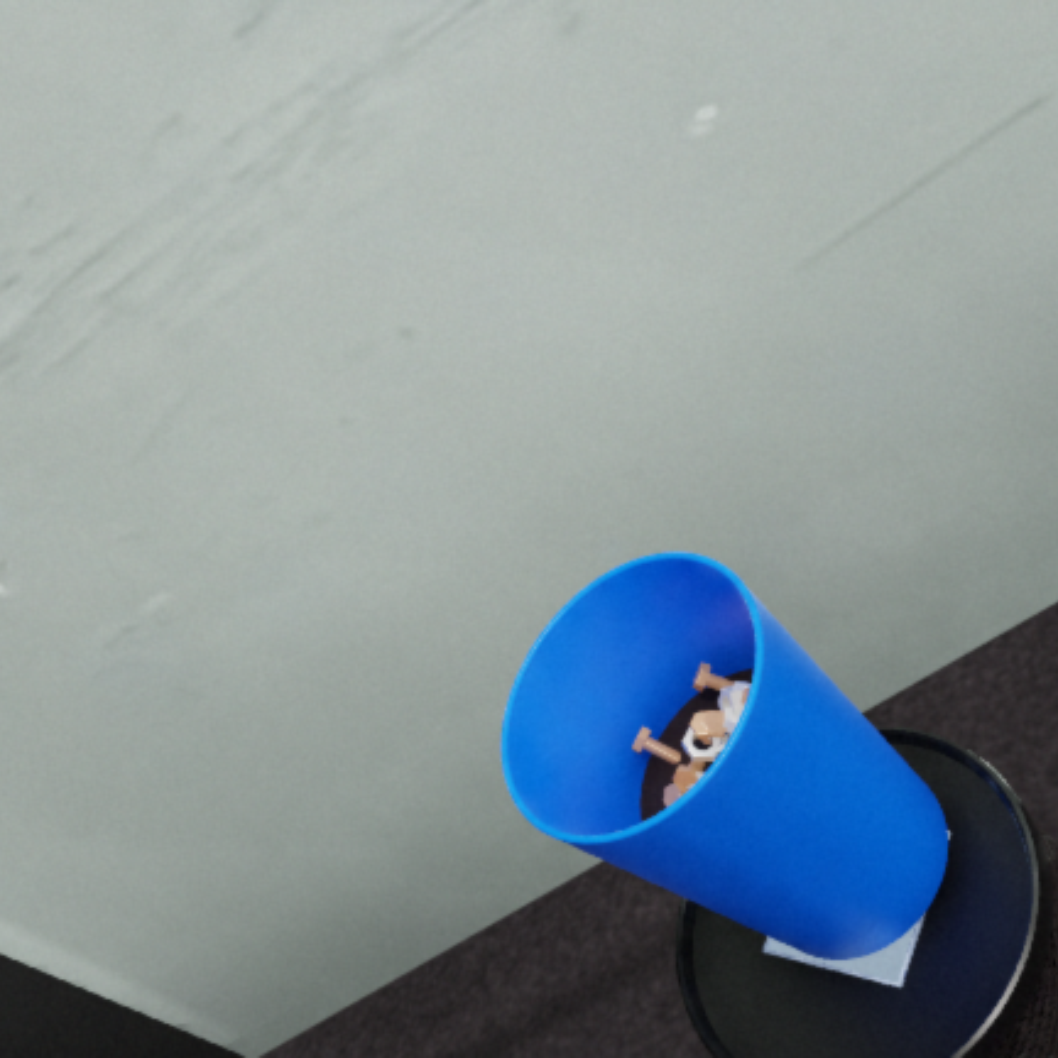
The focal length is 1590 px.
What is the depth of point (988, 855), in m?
0.33
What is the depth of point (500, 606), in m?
0.83
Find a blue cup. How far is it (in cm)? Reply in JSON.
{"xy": [775, 806], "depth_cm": 28.6}
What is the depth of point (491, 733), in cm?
89.5
